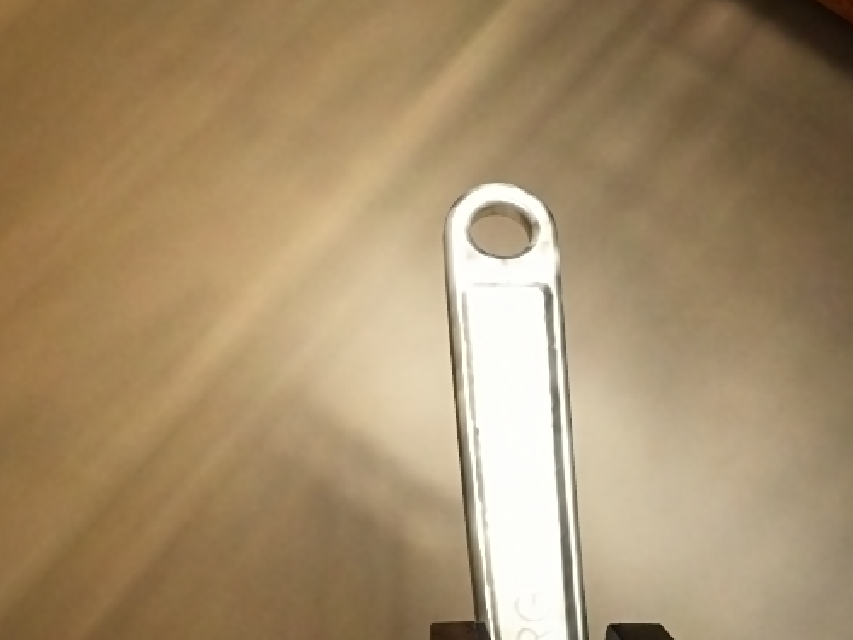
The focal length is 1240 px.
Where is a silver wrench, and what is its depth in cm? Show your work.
Position in the image: (533, 500)
Opposite edges: (460, 465), (573, 456)
Size in pixels = √((573 − 460)² + (465 − 456)²) = 113 px
Real size ≈ 1.6 cm
Distance = focal length × real size ÷ size in pixels = 1240 × 1.6 ÷ 113 = 17.6 cm
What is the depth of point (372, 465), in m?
0.248
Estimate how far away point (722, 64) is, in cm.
29.1
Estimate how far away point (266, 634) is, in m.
0.234
